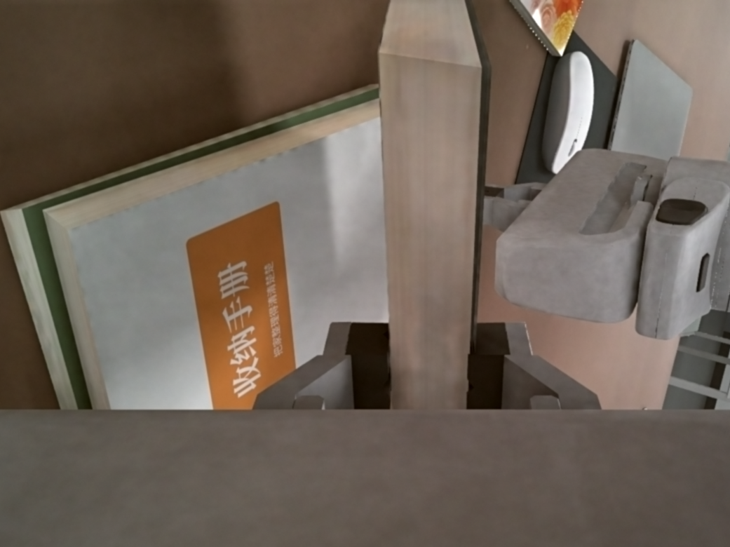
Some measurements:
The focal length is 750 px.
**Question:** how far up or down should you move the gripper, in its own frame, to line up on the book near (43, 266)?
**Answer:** The up/down offset of the book near (43, 266) from the tool axis, in the gripper's frame, is 0.032 metres down.

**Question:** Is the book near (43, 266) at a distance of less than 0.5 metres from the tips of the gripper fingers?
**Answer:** Yes

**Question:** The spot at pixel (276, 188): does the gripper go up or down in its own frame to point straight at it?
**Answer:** In gripper coordinates, the vertical direction toward the spot at pixel (276, 188) is down.

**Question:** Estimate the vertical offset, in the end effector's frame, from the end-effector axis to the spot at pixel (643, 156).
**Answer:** In the gripper's frame, the vertical correction needed to align with the spot at pixel (643, 156) is 0.067 metres down.

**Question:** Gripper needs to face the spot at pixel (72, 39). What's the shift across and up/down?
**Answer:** Depth aside, aligning with the spot at pixel (72, 39) needs a move of 0.143 metres left and 0.048 metres up.

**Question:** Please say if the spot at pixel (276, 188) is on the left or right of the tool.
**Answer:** Aligning the TCP with the spot at pixel (276, 188) requires a shift to the left.

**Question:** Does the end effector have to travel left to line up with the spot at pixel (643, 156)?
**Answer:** No

